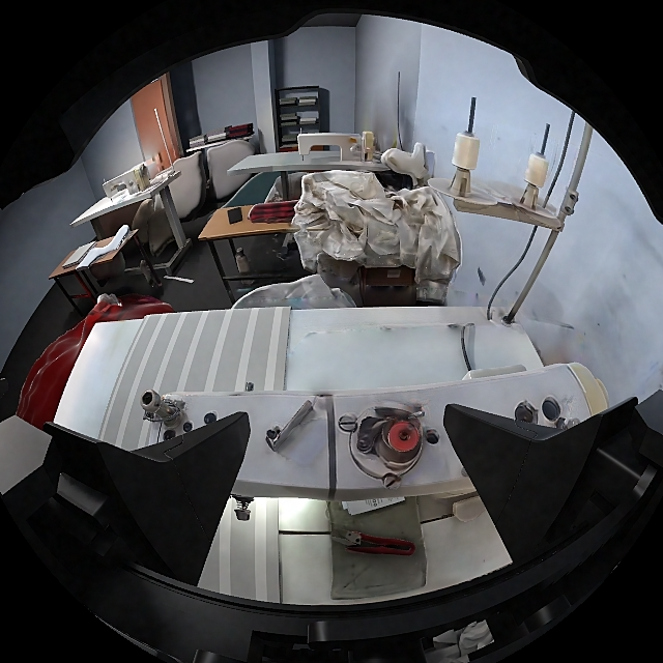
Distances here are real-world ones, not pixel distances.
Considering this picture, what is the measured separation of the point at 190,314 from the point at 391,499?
1.820 ft

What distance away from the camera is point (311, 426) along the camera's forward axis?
0.17 meters

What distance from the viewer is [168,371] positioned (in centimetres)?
43.7

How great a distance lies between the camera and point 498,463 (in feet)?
0.21

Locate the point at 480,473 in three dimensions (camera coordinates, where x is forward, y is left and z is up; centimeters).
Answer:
(7.1, -5.4, -5.1)

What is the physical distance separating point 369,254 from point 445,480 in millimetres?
1011

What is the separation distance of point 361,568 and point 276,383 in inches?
12.88

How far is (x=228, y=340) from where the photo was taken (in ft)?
1.60

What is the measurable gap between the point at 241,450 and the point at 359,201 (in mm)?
1107

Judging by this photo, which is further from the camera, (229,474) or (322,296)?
(322,296)

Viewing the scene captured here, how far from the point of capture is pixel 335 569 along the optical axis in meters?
0.24

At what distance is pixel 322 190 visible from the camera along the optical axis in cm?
97.9

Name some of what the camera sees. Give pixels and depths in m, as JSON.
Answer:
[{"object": "red thread spool", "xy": [404, 447], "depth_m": 0.146}, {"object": "olive green cloth", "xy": [355, 579], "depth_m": 0.226}, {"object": "thread stand", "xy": [528, 205], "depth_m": 0.280}]

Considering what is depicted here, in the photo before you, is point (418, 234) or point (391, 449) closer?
point (391, 449)

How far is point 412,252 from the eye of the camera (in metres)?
1.09

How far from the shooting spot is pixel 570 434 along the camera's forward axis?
3.8 centimetres

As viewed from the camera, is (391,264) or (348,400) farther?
(391,264)

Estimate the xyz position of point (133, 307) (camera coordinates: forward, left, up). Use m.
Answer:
(1.394, 1.380, 0.169)
